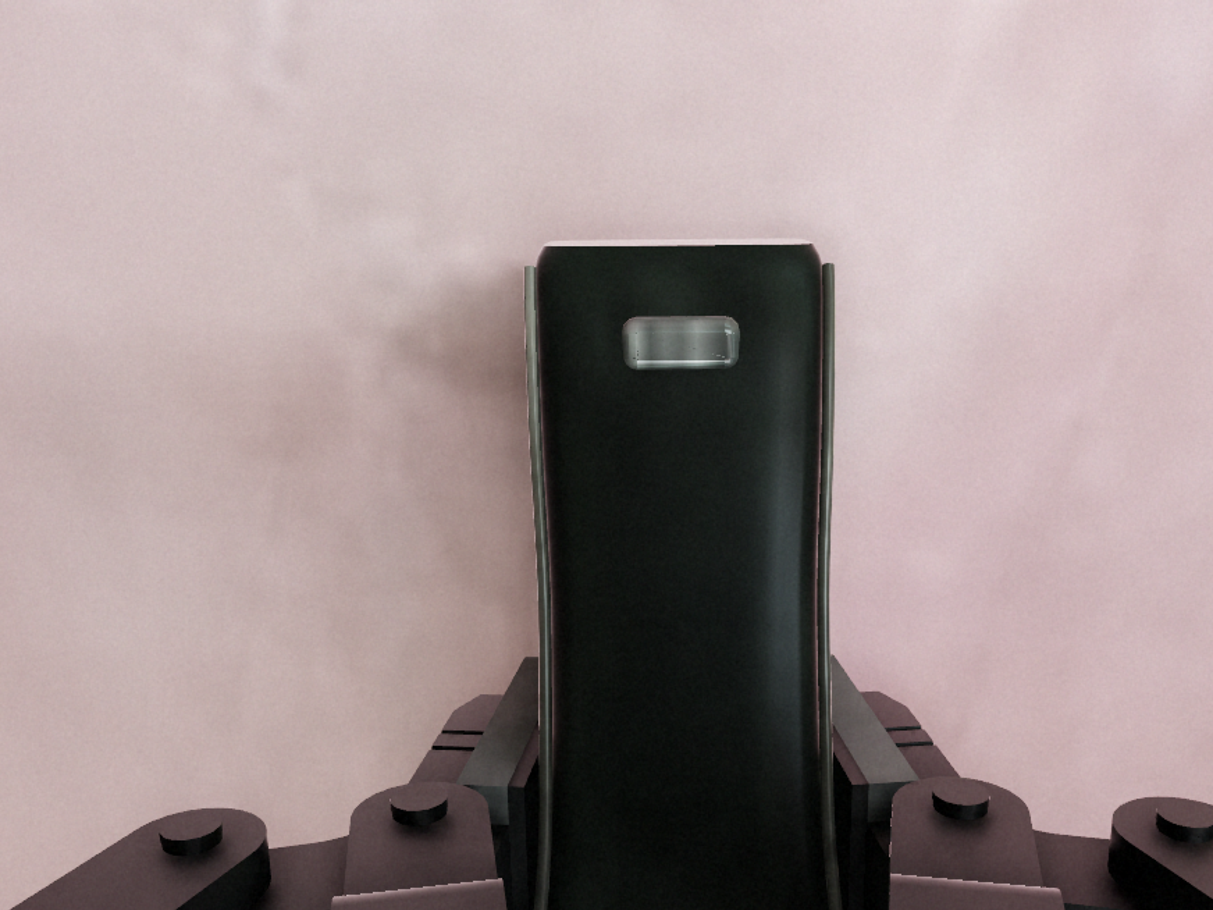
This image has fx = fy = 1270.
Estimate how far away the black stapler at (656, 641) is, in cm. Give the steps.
Physical size ≈ 2.7 cm
Endpoints: (538, 642), (830, 640)
Apparent size = √((830 - 538)² + (642 - 640)²) = 292 px
Depth = focal length × physical size / apparent size = 1270 × 2.7 / 292 = 11.7 cm
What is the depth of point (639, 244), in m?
0.12
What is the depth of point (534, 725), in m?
0.13
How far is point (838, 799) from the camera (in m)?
0.12
